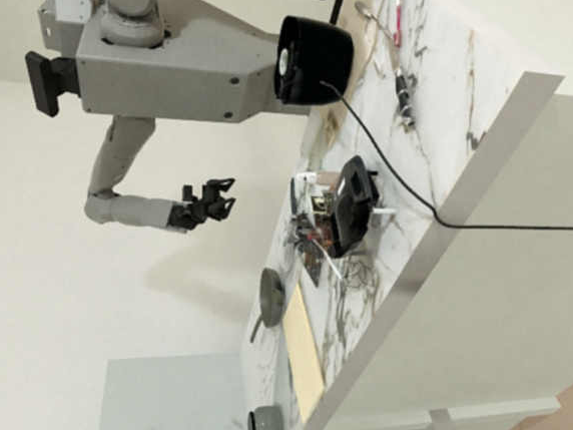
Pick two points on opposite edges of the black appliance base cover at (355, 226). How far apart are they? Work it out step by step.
Real size ≈ 17.6 cm
Edges: (344, 257), (376, 171)
Size in the image = √((376 - 344)² + (257 - 171)²) = 92 px
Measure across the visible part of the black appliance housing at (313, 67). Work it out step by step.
Real size ≈ 18.1 cm
Edges: (308, 107), (320, 21)
Size in the image = √((320 - 308)² + (107 - 21)²) = 87 px
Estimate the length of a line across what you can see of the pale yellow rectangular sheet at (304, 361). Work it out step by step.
Real size ≈ 30.8 cm
Edges: (291, 297), (314, 409)
Size in the image = √((314 - 291)² + (409 - 297)²) = 114 px
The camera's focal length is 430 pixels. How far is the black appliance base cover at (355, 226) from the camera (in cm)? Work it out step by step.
Depth = focal length · real size / size in the image = 430 · 17.6 / 92 = 82.3 cm
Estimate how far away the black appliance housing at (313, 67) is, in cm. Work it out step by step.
Depth = focal length · real size / size in the image = 430 · 18.1 / 87 = 89.5 cm
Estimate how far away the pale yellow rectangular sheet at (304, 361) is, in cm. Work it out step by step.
Depth = focal length · real size / size in the image = 430 · 30.8 / 114 = 116.2 cm
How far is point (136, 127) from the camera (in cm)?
131.4
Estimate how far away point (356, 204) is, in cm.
73.7
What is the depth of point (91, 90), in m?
1.094
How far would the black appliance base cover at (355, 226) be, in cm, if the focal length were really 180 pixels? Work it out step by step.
Depth = focal length · real size / size in the image = 180 · 17.6 / 92 = 34.4 cm
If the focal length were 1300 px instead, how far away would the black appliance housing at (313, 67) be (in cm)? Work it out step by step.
Depth = focal length · real size / size in the image = 1300 · 18.1 / 87 = 270.5 cm
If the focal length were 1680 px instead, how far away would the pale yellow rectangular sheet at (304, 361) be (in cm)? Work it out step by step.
Depth = focal length · real size / size in the image = 1680 · 30.8 / 114 = 453.9 cm
